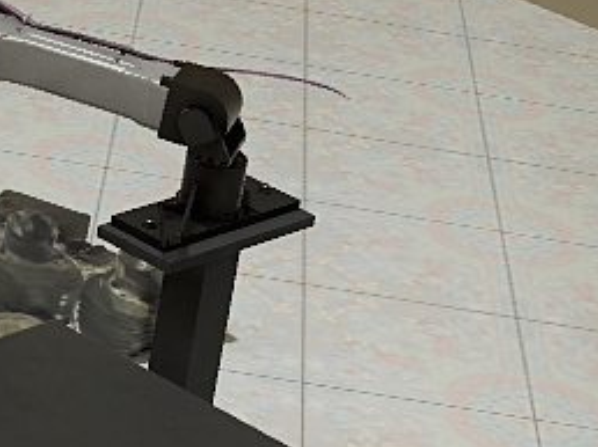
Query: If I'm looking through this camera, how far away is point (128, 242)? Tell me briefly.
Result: Roughly 2.35 m from the viewpoint.
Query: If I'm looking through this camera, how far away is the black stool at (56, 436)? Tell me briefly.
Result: Roughly 2.19 m from the viewpoint.
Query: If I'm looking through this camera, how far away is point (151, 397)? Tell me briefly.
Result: Roughly 2.29 m from the viewpoint.
